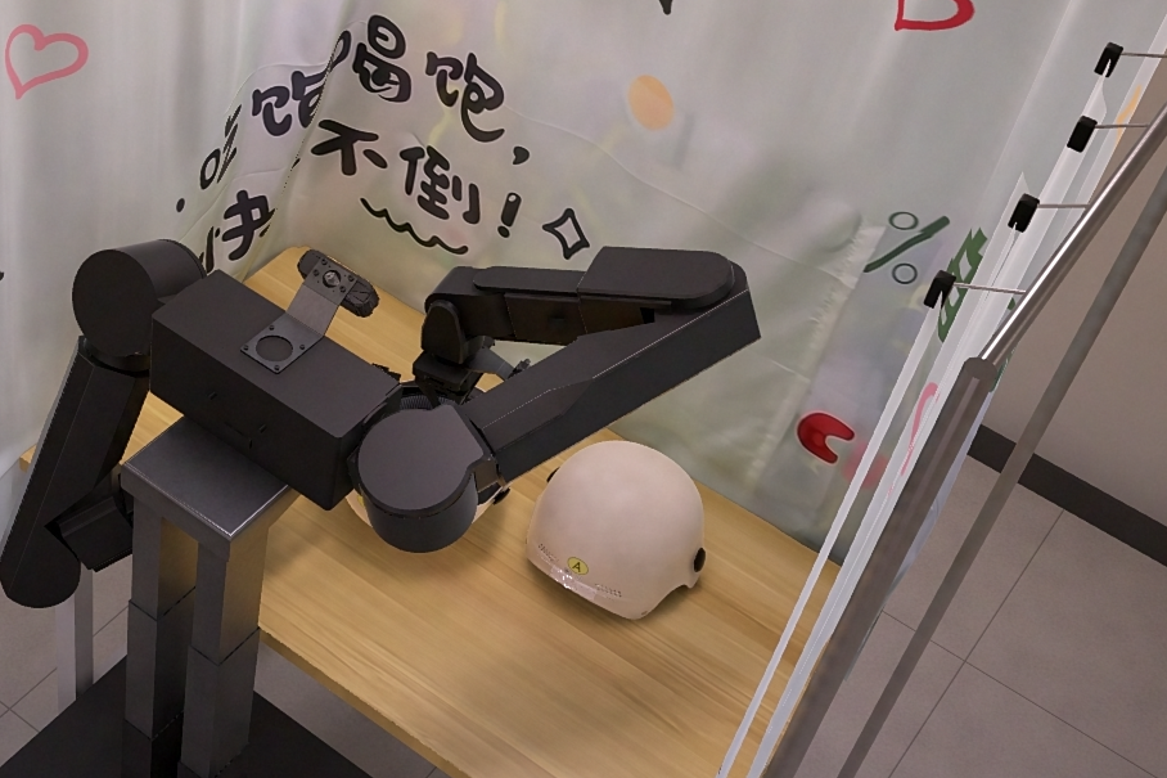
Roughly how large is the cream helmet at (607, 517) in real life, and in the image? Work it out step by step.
Real size ≈ 22.6 cm
Edges: (546, 487), (702, 565)
Size in the image = √((702 − 546)² + (565 − 487)²) = 174 px
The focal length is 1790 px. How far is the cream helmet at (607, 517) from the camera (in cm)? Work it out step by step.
Distance = focal length × real size / size in the image = 1790 × 22.6 / 174 = 232.5 cm
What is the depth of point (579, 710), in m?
2.189
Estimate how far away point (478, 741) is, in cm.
214.2
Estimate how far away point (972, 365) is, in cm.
115.2
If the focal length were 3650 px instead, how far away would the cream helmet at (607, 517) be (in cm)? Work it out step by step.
Distance = focal length × real size / size in the image = 3650 × 22.6 / 174 = 474.1 cm
